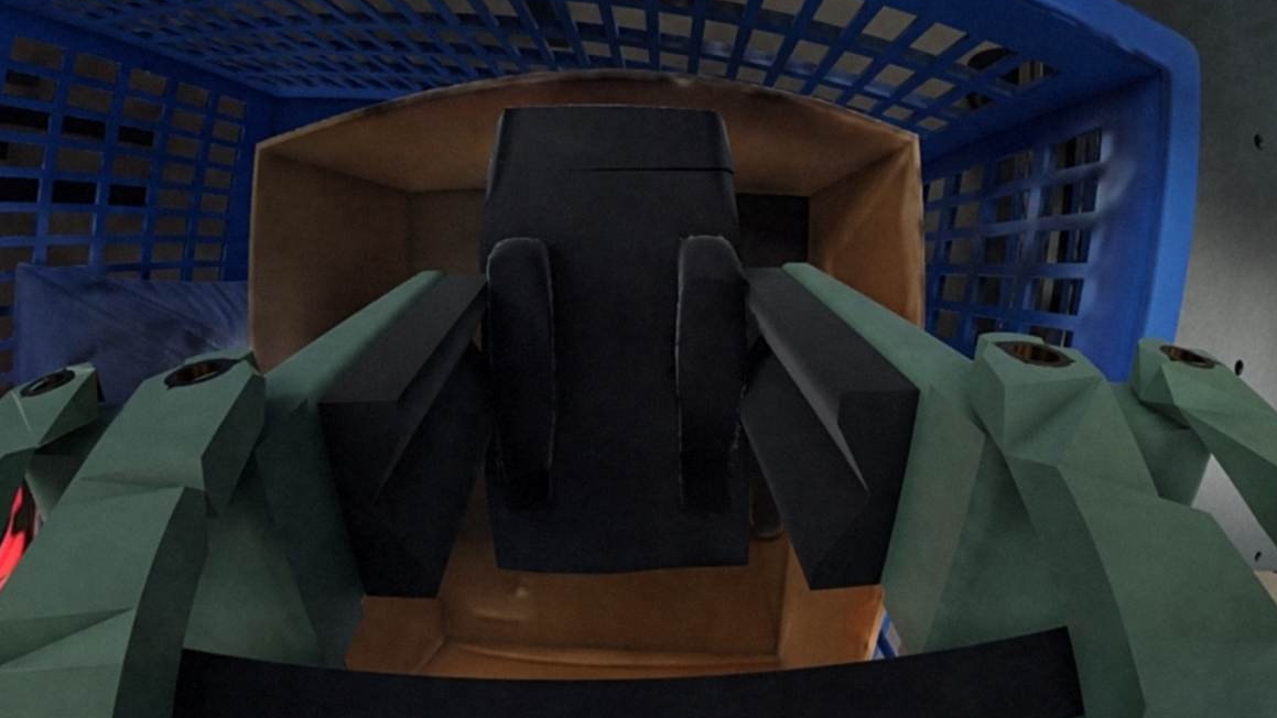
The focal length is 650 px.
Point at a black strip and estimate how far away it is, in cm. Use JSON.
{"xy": [587, 312], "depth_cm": 9.8}
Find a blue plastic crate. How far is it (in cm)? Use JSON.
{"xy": [1139, 116], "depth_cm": 23.2}
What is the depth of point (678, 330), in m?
0.095
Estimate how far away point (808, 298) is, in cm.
7.9
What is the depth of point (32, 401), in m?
0.040
